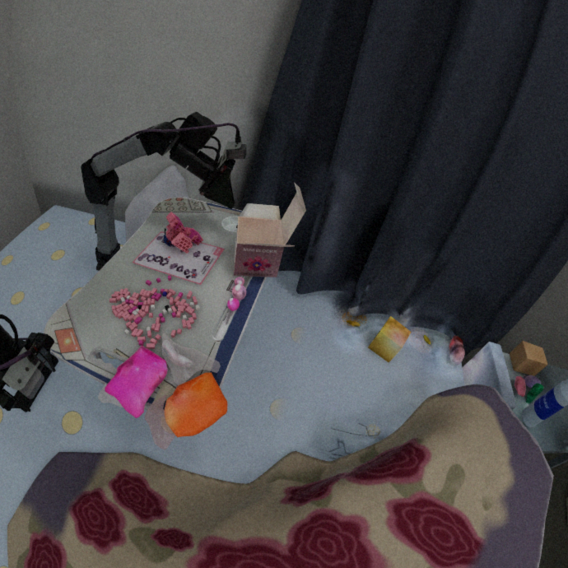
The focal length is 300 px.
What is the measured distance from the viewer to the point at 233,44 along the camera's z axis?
2.200 ft

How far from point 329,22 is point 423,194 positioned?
0.489 metres

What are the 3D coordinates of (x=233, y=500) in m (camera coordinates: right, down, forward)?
(-0.116, 0.474, 0.534)

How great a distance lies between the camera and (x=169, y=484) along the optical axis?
21.25 inches

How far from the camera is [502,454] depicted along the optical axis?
47.8 centimetres

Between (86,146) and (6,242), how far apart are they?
0.769 m

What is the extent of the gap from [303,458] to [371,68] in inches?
36.61

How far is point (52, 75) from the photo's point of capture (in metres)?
0.774

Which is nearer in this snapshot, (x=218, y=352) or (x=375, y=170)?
(x=218, y=352)

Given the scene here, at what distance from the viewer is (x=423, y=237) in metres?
0.782

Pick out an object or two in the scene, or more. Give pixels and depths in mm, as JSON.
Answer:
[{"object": "small carton", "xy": [533, 359], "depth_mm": 768}, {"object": "orange bag", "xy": [187, 407], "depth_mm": 431}, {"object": "open cardboard box", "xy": [268, 237], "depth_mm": 743}, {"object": "pink bag", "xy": [137, 371], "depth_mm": 457}, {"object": "translucent whitish bag", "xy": [185, 360], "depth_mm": 499}]

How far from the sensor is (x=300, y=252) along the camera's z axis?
104.7 cm

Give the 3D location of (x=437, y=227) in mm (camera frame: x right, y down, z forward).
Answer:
(424, -158, 747)

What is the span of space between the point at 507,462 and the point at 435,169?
2.371 feet

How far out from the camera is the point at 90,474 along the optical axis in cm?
48.7

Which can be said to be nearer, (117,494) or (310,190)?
(117,494)

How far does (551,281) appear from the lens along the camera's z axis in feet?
2.362

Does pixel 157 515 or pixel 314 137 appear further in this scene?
pixel 314 137
